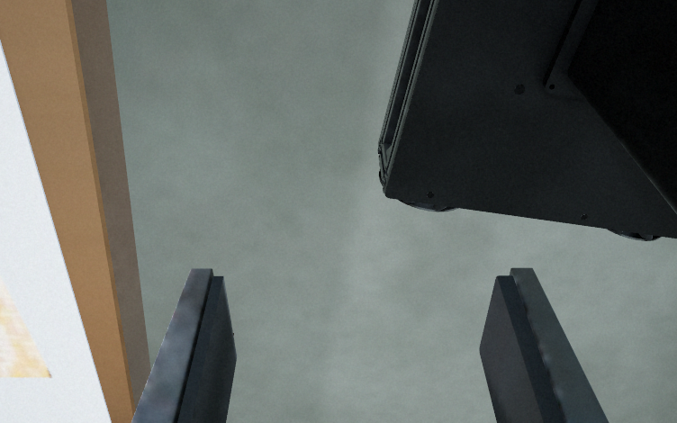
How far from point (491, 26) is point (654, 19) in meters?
0.168

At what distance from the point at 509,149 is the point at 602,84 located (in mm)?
166

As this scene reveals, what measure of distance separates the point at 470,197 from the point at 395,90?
17.9 cm

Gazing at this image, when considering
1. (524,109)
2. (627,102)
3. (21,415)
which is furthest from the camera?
(524,109)

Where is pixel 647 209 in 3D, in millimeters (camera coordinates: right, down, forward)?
(419, -3, 778)

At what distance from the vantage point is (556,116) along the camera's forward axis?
691mm

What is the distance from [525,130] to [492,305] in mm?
633

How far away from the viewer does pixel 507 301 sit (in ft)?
0.341

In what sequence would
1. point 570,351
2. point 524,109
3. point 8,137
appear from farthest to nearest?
point 524,109 → point 8,137 → point 570,351

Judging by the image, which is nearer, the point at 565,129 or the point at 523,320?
the point at 523,320

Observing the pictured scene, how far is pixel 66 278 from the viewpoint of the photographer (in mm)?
181

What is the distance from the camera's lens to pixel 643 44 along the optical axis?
51.0cm

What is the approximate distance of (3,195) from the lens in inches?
6.36

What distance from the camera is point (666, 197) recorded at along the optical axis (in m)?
0.456

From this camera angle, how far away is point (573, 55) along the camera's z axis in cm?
63.2

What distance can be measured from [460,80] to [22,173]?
571 millimetres

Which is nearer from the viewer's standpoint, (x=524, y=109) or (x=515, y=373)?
(x=515, y=373)

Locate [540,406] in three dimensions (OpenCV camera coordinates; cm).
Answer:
(3.1, 2.9, 8.7)

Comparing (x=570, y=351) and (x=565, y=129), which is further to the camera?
(x=565, y=129)

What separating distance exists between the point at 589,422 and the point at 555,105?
25.86 inches

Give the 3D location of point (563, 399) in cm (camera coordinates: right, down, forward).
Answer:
(3.4, 2.8, 8.7)

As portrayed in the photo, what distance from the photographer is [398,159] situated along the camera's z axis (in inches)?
28.55

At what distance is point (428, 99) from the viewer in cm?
67.5
